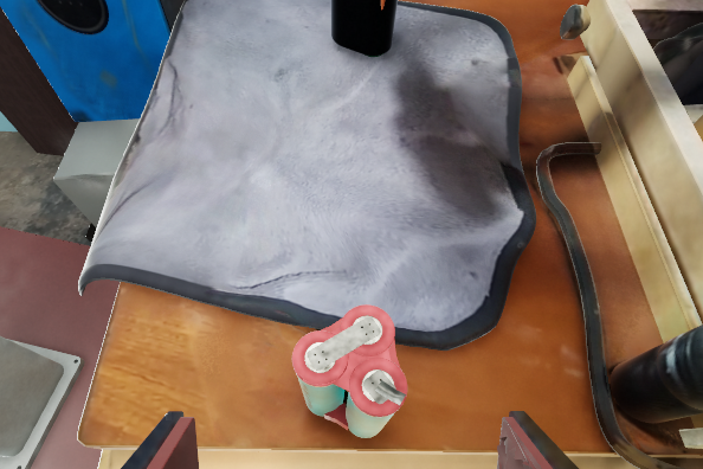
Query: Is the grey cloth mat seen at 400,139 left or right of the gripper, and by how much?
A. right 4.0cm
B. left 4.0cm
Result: A.
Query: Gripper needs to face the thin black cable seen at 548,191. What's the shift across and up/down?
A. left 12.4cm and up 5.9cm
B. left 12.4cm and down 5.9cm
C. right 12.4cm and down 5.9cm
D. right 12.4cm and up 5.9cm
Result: D.
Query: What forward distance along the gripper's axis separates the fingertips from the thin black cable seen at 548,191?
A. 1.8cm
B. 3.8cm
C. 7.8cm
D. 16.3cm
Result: D.
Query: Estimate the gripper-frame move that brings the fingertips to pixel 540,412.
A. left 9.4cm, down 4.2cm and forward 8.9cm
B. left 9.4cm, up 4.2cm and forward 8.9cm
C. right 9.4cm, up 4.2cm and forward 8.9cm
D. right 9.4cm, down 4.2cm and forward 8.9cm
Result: D.
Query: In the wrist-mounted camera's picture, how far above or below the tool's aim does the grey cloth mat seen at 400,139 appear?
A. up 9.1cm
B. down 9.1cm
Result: A.
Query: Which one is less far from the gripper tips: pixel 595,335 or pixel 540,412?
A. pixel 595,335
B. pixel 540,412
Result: B.
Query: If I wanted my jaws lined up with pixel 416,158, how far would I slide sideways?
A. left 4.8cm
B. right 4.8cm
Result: B.
